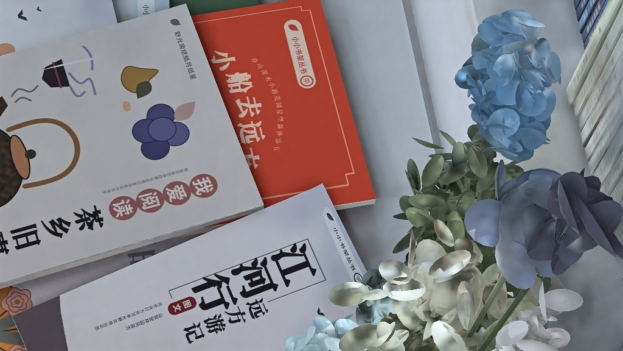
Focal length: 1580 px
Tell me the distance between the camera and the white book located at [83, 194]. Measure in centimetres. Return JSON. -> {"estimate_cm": 99.6}
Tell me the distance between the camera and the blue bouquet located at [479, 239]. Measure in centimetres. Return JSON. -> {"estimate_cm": 62.6}
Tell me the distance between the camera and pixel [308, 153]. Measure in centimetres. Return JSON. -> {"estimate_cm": 102.6}
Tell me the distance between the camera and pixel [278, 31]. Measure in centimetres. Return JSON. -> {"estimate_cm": 107.6}
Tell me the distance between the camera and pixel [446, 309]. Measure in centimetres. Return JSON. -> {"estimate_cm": 70.6}
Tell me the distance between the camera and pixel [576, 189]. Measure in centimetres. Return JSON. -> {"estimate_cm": 58.4}
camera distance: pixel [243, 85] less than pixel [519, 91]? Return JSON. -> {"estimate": false}
